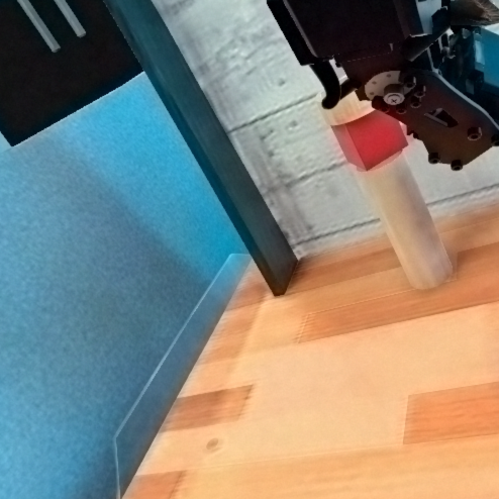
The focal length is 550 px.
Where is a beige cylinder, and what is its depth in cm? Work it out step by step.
Position in the image: (405, 197)
Edges: (385, 231), (429, 212)
Size in pixels = √((429 - 385)² + (231 - 212)²) = 48 px
Physical size ≈ 2.8 cm
Depth = focal length × physical size / size in pixels = 550 × 2.8 / 48 = 32.1 cm
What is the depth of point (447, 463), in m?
0.24
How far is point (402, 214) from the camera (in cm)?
32.1
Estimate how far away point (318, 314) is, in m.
0.38
